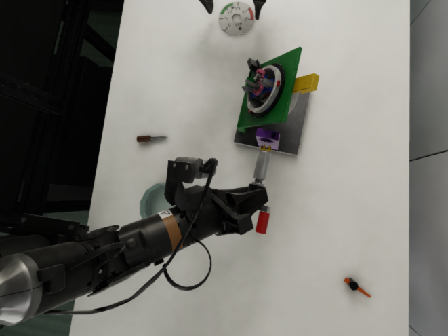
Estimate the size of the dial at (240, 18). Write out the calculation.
Real size ≈ 7.5 cm
Edges: (218, 18), (253, 18)
Apparent size = 253 - 218 = 35 px
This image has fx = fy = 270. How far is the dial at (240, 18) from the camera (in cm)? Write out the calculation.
Depth = focal length × real size / apparent size = 270 × 7.5 / 35 = 57.9 cm
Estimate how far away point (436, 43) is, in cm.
62.8
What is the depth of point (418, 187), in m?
0.659
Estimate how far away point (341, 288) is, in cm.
47.7
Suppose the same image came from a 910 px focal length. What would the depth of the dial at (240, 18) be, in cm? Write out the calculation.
Depth = focal length × real size / apparent size = 910 × 7.5 / 35 = 195.0 cm
